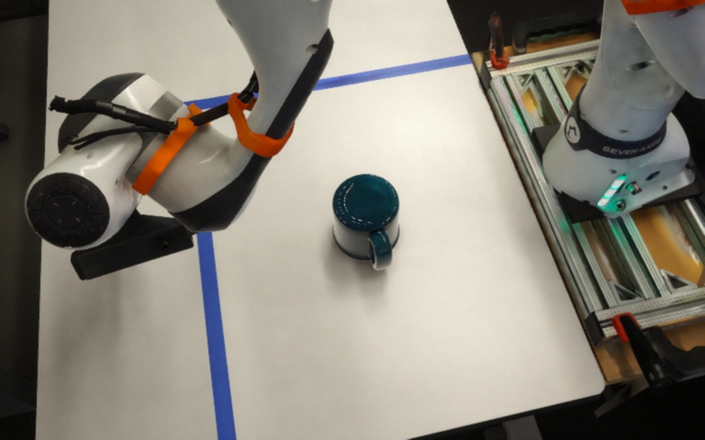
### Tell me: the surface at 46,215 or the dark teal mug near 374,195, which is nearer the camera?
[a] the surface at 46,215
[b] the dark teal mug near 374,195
[a]

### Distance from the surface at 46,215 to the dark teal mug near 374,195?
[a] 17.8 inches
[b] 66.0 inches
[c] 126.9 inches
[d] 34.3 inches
[a]

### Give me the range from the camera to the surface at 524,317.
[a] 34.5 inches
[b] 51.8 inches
[a]

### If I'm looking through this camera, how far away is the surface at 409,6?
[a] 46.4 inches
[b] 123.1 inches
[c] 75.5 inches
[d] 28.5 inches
[a]

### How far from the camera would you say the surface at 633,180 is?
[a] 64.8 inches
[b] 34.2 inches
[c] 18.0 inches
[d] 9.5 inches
[b]

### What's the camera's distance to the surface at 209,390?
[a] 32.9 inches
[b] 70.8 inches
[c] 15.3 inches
[a]

